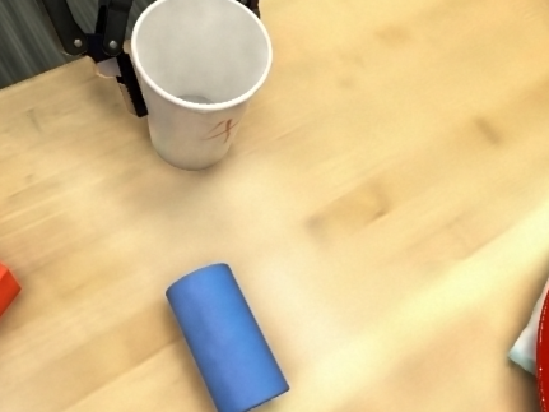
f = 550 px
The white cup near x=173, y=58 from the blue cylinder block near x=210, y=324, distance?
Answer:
7 in
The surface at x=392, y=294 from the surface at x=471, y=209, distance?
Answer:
4 in
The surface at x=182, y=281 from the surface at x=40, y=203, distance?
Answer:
4 in
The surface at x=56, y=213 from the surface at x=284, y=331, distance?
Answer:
6 in
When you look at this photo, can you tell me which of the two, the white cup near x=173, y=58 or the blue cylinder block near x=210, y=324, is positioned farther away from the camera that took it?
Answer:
The white cup
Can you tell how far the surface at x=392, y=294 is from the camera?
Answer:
14 in
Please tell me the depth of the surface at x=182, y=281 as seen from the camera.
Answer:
12 in
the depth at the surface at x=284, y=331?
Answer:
13 in
